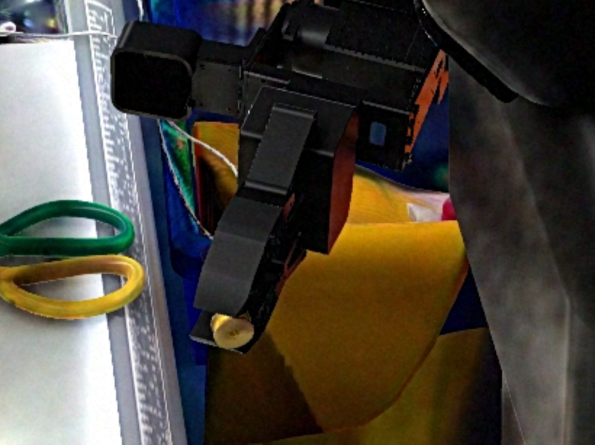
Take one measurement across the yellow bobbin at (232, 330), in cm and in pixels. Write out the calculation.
Physical span ~ 2.1 cm
Endpoints: (212, 331), (253, 329)
Span in the image = sqrt((253 - 212)**2 + (331 - 329)**2) = 41 px
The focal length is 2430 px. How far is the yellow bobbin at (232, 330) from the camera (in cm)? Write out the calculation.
Depth = focal length * physical span / span in the image = 2430 * 2.1 / 41 = 124.5 cm
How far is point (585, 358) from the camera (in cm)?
97.9
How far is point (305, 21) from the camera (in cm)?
139.7
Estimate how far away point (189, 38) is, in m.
1.37
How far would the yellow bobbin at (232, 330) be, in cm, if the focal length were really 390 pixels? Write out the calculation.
Depth = focal length * physical span / span in the image = 390 * 2.1 / 41 = 20.0 cm
